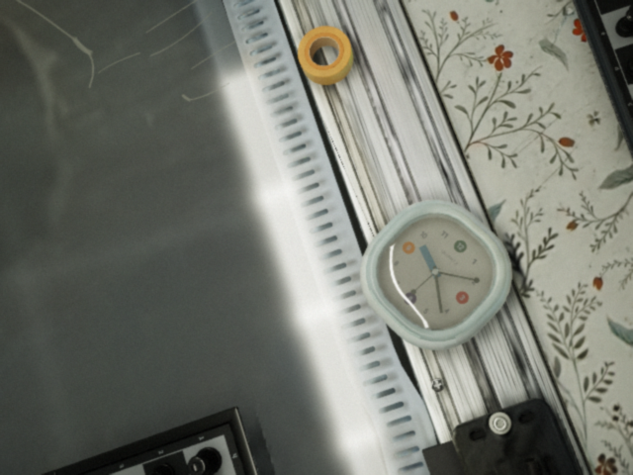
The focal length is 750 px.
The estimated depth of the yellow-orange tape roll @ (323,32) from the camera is 0.571 m.
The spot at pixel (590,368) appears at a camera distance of 0.522 m.
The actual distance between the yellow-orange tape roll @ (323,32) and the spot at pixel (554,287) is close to 0.254 m.
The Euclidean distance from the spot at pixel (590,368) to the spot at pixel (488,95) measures 0.211 m.
